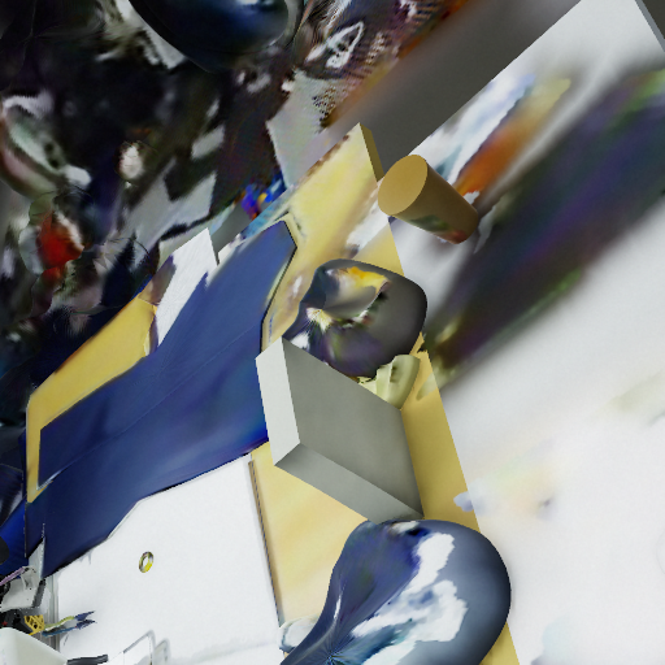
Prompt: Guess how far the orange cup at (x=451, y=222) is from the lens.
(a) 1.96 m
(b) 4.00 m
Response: a

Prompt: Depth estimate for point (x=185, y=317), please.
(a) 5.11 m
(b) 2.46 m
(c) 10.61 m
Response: b

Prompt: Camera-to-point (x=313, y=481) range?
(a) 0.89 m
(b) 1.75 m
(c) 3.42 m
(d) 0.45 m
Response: b

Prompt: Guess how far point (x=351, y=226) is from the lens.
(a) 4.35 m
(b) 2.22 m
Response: b

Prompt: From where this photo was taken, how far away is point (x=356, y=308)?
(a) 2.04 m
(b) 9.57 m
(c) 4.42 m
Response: a

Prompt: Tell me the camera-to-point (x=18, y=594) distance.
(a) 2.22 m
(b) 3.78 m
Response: a

